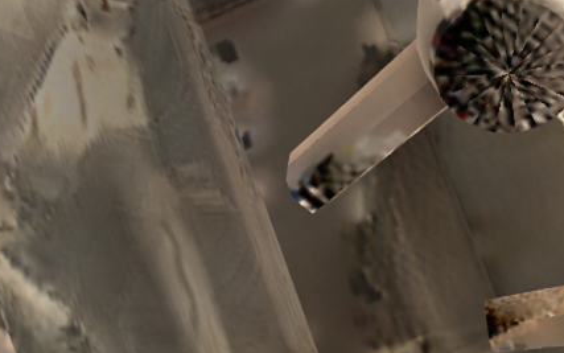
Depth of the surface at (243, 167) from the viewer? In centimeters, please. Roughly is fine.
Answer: 26
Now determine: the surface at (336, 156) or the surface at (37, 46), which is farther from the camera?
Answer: surface at (37, 46)
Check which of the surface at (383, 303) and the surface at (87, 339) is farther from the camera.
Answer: surface at (383, 303)
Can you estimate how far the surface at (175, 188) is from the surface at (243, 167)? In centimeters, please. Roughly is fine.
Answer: 3
